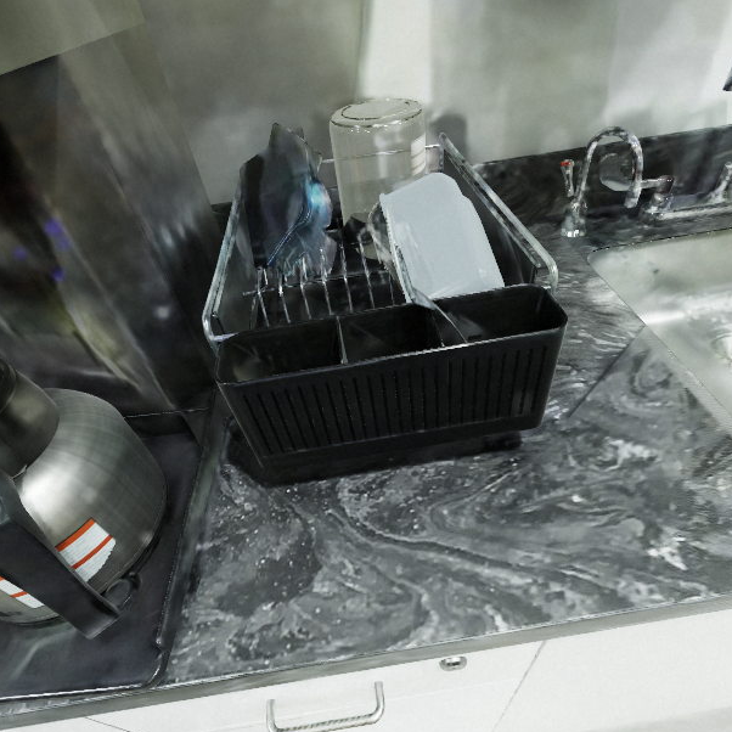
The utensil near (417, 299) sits 32.3 cm from the camera.
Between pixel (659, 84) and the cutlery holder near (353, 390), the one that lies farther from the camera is pixel (659, 84).
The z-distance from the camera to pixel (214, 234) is 51.5 cm.
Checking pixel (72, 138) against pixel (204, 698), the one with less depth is pixel (72, 138).
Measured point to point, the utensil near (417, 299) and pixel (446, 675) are 35.9 cm apart.
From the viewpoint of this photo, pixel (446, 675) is 41.8 cm away.
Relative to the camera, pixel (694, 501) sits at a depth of 36.7 cm.
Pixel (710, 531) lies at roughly 34.7 cm from the camera.
